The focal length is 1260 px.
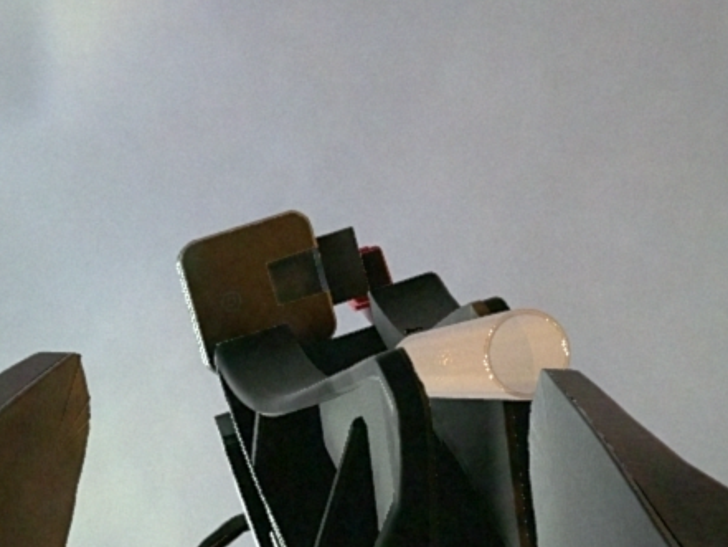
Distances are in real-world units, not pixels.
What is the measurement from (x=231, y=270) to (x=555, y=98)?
1.450 ft

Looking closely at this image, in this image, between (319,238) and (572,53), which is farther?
(572,53)

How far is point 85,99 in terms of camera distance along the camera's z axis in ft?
2.77

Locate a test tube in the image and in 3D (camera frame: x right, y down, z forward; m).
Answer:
[534, 341], at (0.025, 0.010, 0.186)

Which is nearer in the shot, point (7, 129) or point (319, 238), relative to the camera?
point (319, 238)

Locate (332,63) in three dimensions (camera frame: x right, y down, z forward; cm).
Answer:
(-2.0, -13.3, 80.2)

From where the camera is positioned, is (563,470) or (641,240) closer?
(563,470)

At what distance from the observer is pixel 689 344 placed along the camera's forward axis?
2.394 feet

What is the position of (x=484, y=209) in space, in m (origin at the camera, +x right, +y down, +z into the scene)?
(0.074, -0.039, 0.768)

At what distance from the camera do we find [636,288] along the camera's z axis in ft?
2.43

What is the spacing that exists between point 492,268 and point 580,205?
0.213 ft

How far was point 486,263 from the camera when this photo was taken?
0.77 meters

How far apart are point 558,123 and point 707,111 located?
0.290 ft

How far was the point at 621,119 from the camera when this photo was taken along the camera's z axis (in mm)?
752

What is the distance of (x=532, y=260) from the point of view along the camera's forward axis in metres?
0.76

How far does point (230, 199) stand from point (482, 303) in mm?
599

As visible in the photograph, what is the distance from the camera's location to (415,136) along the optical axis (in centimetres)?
78.4

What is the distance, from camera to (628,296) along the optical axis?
74.1 centimetres
